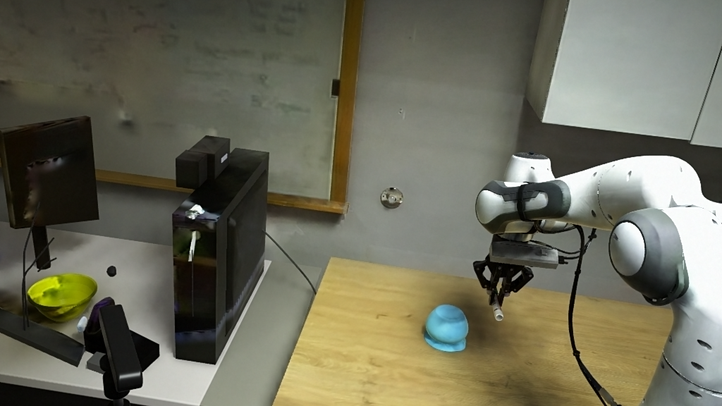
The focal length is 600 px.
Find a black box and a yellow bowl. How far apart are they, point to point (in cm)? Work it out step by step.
Black box: pixel (220, 257), depth ≈ 142.1 cm
Yellow bowl: pixel (73, 292), depth ≈ 168.4 cm
Offset in the image plane ≈ 49.1 cm
Depth offset = 168.4 − 142.1 = 26.3 cm
Straight-line distance = √(offset in the image plane² + depth offset²) = √(49.1² + 26.3²) = 55.7 cm
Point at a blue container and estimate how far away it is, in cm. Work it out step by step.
Position in the image: (442, 326)
Edges: (442, 350), (450, 305)
Apparent size = √((450 − 442)² + (350 − 305)²) = 46 px
Actual size ≈ 10.9 cm
Distance = focal length × actual size ÷ apparent size = 600 × 10.9 ÷ 46 = 142.2 cm
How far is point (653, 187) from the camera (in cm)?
80.0
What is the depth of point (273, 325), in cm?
168.8
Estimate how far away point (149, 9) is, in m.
1.84
